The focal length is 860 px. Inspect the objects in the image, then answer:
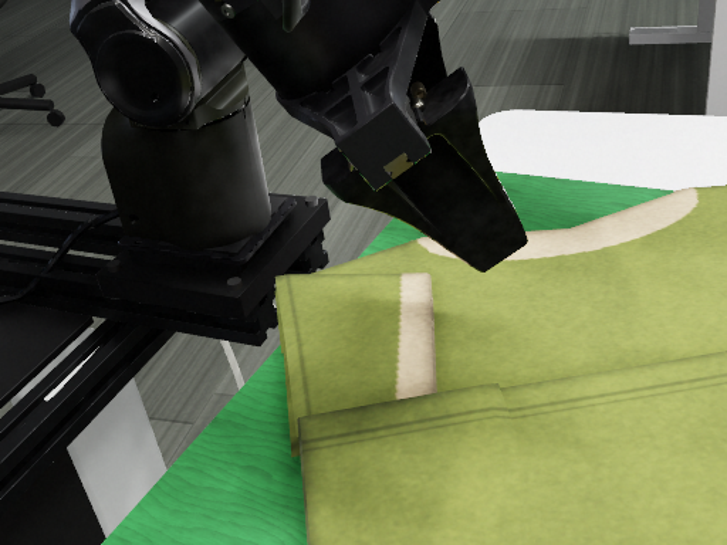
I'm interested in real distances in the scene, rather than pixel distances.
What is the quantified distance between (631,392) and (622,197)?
170 mm

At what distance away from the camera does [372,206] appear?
0.280 metres

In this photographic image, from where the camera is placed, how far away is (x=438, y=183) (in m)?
0.292

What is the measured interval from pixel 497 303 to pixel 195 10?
0.241 m

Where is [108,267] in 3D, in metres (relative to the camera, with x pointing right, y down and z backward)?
(-0.166, -0.003, -0.564)

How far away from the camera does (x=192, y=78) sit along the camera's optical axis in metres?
0.466

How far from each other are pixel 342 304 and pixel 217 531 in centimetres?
13.1

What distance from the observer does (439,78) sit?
0.329 m

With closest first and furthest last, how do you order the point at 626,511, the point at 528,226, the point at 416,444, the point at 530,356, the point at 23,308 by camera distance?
the point at 626,511, the point at 416,444, the point at 530,356, the point at 528,226, the point at 23,308

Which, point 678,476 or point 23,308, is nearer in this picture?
point 678,476

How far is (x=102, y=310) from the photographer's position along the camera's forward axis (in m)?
0.602

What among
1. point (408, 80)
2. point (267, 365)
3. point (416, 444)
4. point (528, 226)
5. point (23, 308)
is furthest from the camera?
point (23, 308)

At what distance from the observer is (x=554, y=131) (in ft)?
2.399

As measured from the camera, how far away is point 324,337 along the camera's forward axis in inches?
15.27

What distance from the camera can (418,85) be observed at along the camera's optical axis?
0.275 metres

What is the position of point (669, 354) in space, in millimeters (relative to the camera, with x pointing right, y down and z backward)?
(126, 34, -355)

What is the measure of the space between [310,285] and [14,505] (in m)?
0.253

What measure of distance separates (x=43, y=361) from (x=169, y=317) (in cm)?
8.5

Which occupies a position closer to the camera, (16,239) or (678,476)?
(678,476)

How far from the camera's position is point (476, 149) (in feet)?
0.902

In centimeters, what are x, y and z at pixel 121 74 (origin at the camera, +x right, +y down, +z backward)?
(-13.3, -10.9, -47.4)

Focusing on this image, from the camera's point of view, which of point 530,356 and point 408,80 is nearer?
point 408,80

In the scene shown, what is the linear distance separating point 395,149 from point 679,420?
15.9 cm
